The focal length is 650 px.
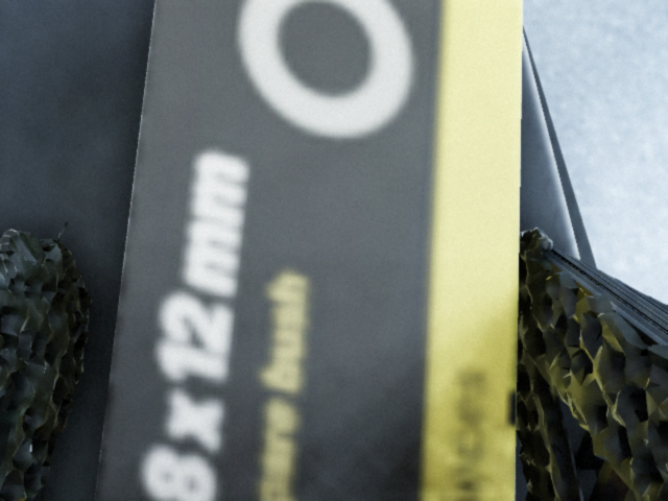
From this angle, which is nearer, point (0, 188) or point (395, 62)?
point (395, 62)

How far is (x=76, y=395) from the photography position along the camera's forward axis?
0.099 meters

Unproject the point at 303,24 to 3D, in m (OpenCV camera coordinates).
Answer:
(-0.004, -0.027, 0.079)

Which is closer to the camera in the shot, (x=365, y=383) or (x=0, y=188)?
(x=365, y=383)

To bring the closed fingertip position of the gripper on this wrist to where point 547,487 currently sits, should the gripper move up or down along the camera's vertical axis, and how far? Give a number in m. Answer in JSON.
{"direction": "down", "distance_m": 0.023}

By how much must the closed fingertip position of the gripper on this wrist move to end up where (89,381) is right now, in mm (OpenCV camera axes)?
(-31, 16, 9)

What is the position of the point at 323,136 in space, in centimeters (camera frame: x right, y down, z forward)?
(-0.1, -1.3, 7.7)

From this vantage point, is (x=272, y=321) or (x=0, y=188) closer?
(x=272, y=321)

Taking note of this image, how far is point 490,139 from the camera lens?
7.6 cm

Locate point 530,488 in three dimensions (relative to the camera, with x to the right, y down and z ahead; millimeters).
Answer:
(24, 29, 79)

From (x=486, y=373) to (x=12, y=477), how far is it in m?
0.055

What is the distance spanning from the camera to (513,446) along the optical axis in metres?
0.071

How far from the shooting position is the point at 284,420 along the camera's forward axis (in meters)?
0.072

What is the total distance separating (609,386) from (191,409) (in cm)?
4.3

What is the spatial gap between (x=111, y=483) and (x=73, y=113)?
0.062 m

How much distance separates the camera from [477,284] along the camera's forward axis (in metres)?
0.074

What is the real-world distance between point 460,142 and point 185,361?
4.0 cm

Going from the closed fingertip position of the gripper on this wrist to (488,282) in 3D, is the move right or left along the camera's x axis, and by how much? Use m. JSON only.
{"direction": "right", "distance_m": 0.023}

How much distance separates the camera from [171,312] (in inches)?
2.91

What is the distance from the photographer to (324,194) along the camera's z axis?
0.076m

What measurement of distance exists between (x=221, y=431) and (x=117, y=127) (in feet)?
0.187

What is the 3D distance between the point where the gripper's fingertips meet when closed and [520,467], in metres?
0.044

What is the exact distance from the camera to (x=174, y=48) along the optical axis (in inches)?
3.12

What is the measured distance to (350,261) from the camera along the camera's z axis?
7.4cm
